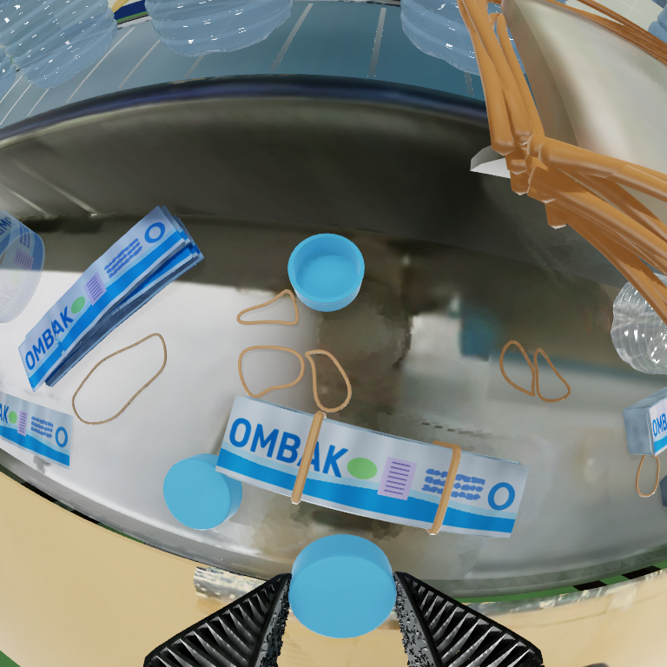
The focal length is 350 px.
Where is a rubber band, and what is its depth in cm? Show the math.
Position in the image: (240, 365)
Endpoints: (239, 377), (301, 356)
Size in pixels = √((301 − 239)² + (377 − 356)²) = 65 px
Physical size ≈ 3.0 cm
Depth = focal length × physical size / size in pixels = 350 × 3.0 / 65 = 16.2 cm
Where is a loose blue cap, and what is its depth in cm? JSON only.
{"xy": [357, 571], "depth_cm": 8.2}
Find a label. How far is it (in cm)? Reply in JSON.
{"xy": [31, 431], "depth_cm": 14.6}
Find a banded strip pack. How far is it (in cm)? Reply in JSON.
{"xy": [476, 485], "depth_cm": 10.9}
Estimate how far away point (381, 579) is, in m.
0.08
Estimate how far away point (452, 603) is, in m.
0.07
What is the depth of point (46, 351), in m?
0.14
